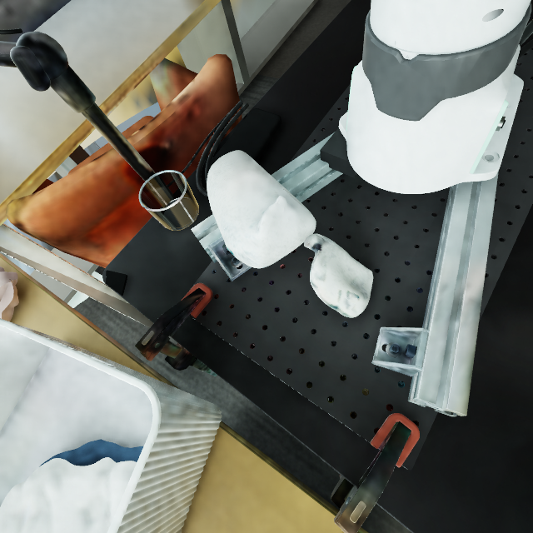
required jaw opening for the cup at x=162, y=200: 3.4 inches
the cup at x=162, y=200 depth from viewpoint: 19.0 inches
